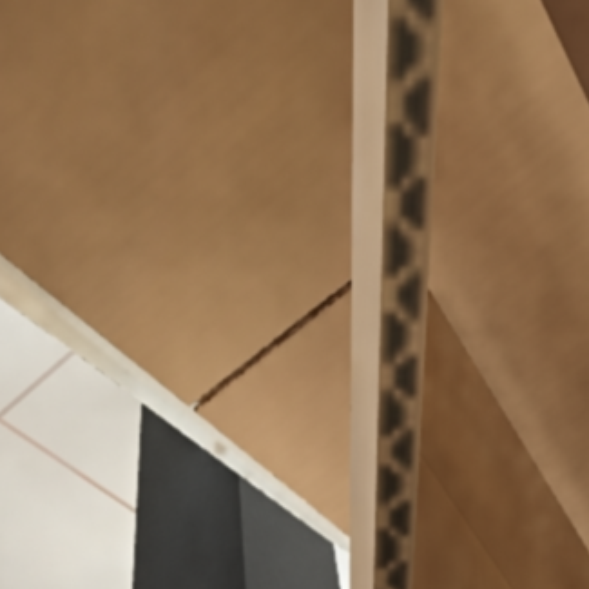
How far is it from the surface at x=9, y=20 over to the surface at x=586, y=497, in cm?
35.0
Report the depth value at the surface at x=586, y=497. Report lengths in cm.
58.9
Compare the depth of the surface at x=397, y=526 and the surface at x=9, y=20; which is closer to the camera?
surface at x=397, y=526
Is the surface at x=417, y=319 further back in the scene than the surface at x=308, y=216? Reply YES or NO.
NO
Depth estimate for the surface at x=251, y=290, please. Report lengths in cm.
51.3
